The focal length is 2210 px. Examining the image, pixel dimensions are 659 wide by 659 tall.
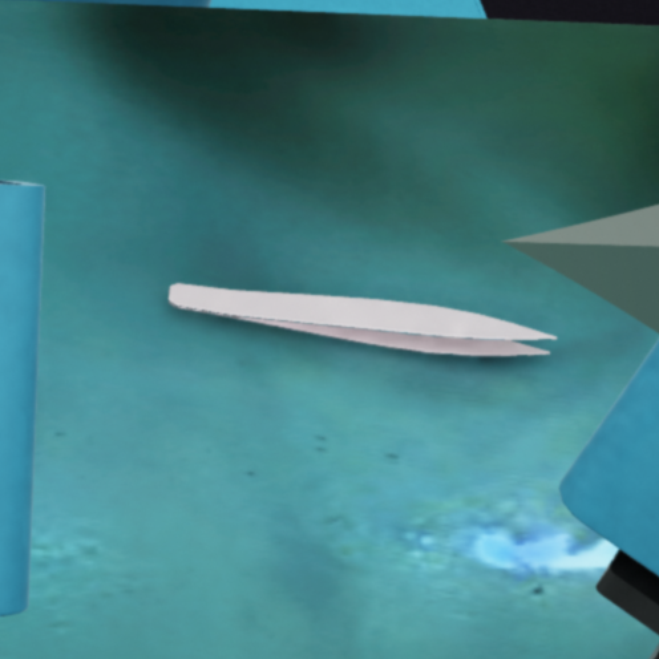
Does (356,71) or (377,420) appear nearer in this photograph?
(377,420)

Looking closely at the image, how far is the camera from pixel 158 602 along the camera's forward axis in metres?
0.536

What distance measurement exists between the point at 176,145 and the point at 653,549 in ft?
0.737

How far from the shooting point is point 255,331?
58.7cm

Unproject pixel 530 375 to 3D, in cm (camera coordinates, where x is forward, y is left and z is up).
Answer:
(60.1, -5.5, -1.2)

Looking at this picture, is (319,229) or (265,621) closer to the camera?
(265,621)

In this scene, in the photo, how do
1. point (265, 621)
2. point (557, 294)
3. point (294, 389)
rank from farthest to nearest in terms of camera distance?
point (557, 294)
point (294, 389)
point (265, 621)

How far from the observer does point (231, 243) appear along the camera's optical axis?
0.601 meters

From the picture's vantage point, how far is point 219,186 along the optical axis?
0.611 meters

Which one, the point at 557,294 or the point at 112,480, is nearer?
the point at 112,480

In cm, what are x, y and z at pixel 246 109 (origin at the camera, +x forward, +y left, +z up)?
(62.8, 2.4, 6.3)

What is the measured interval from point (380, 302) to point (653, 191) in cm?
10.5

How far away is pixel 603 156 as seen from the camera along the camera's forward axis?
651 millimetres

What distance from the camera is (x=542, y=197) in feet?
2.089

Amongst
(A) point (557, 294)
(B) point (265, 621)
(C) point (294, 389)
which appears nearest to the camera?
(B) point (265, 621)

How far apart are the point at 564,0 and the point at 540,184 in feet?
3.652

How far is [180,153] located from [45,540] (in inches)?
5.05

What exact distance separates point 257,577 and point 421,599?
0.139ft

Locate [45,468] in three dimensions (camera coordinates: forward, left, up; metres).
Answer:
(0.549, 0.071, -0.035)

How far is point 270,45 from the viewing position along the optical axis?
64.3cm

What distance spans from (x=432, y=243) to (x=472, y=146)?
0.039m

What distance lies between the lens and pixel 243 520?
1.820 ft

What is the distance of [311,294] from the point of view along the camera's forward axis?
598mm
